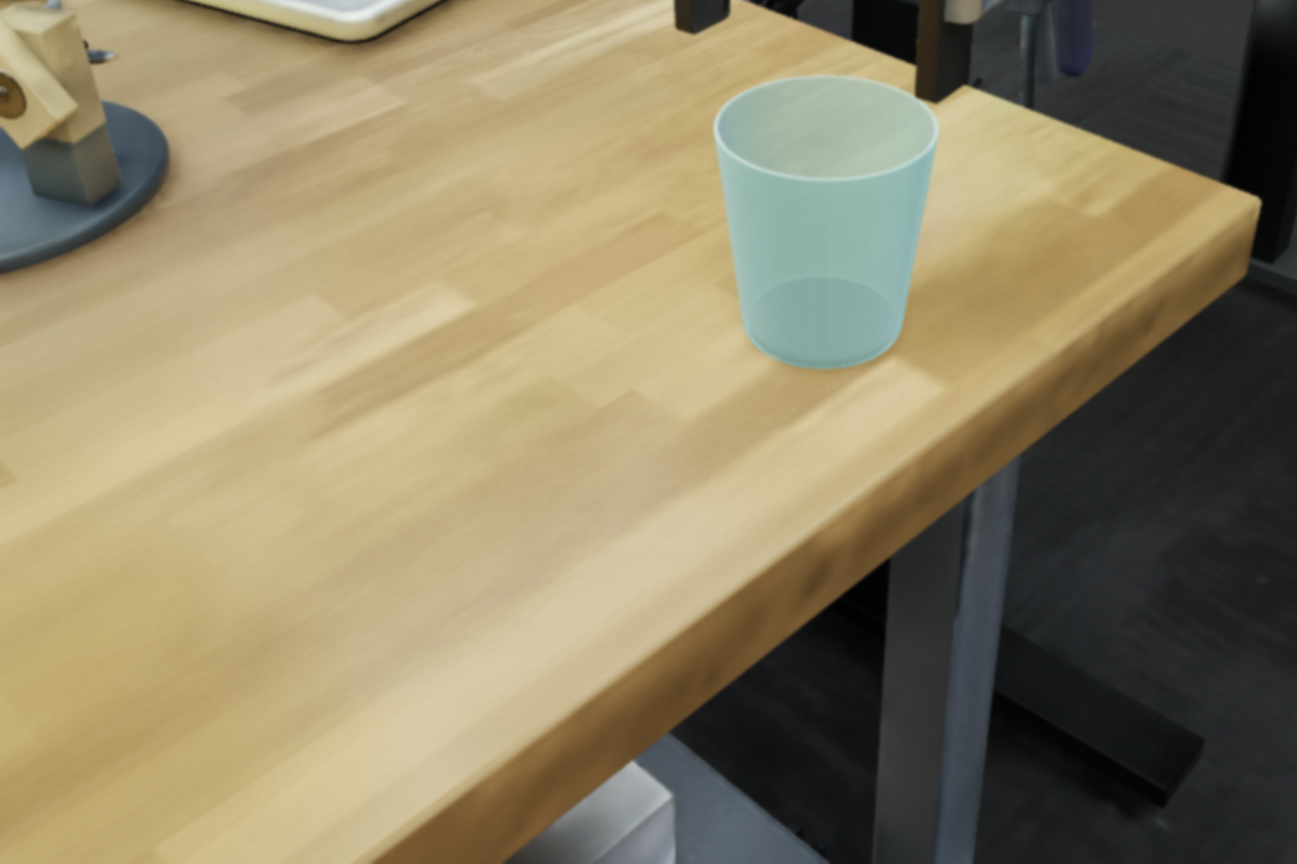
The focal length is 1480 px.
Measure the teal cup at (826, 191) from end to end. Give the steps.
Actual size ≈ 10.5 cm
Edges: (826, 75), (826, 368)
Size in the image = 368 - 75 = 293 px
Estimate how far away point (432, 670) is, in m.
0.412
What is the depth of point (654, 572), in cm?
44.2
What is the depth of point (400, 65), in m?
0.734
